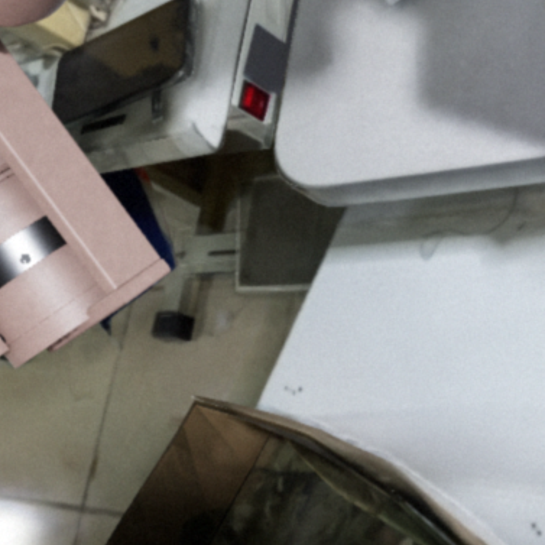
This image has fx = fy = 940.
Operator: Pick the nearer of the spot at (365, 226) and the spot at (135, 28).
Robot: Closer: the spot at (135, 28)
Operator: I'd like to know which is nearer the camera: the spot at (33, 343) or the black smartphone at (99, 91).
Robot: It's the spot at (33, 343).
Operator: Is it the case that the spot at (489, 506) is closer to the camera than the spot at (312, 464)? Return a boolean.
Robot: True
Operator: So how far away from us is the spot at (418, 288) in this picture?
Robot: The camera is 89.5 cm from the spot at (418, 288).
Operator: How far from the black smartphone at (99, 91) is the spot at (489, 506)?
Robot: 47.2 cm
